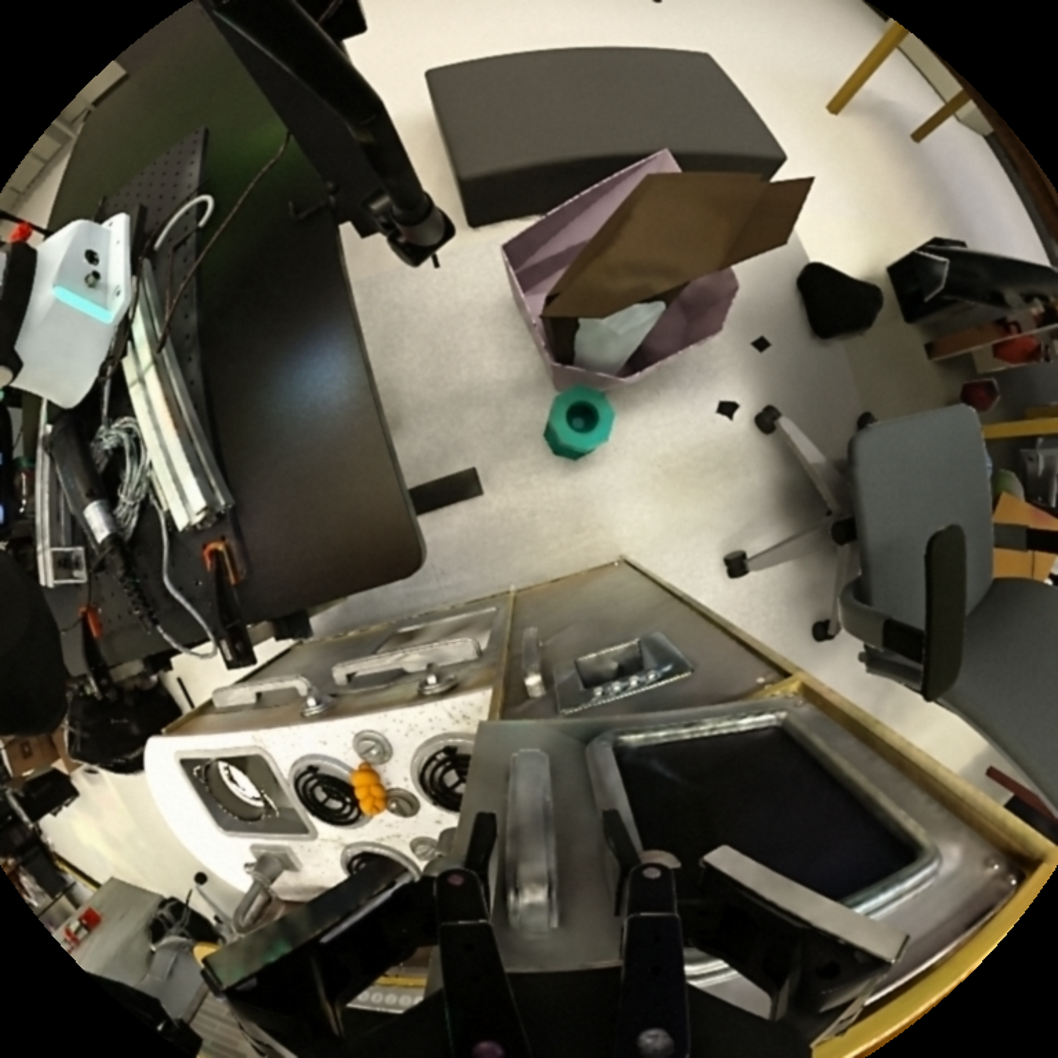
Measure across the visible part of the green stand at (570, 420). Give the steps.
Real size ~ 12.3 cm
Edges: (548, 414), (610, 432)
Size in pixels = sqrt((610 - 548)**2 + (432 - 414)**2) = 65 px
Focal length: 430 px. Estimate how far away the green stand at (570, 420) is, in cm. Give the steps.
Depth = focal length * real size / size in pixels = 430 * 12.3 / 65 = 81.4 cm
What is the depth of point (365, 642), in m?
0.891
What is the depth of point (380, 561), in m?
0.320
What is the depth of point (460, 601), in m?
1.040
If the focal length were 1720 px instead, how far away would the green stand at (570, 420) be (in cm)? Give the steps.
Depth = focal length * real size / size in pixels = 1720 * 12.3 / 65 = 325.5 cm
